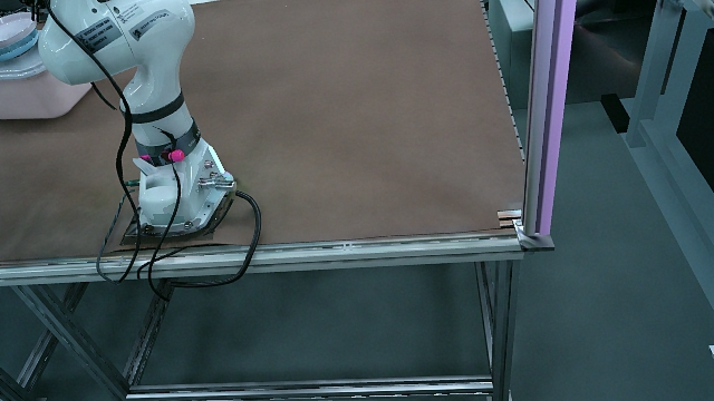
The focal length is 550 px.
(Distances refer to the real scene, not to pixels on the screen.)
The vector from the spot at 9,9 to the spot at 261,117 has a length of 1.55 meters.
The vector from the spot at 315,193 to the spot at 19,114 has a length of 0.94 meters.
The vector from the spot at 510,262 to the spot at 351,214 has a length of 0.31 meters.
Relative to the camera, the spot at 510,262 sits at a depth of 1.04 meters.
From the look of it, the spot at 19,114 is 1.48 meters from the camera.
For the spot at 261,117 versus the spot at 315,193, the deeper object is the spot at 261,117.
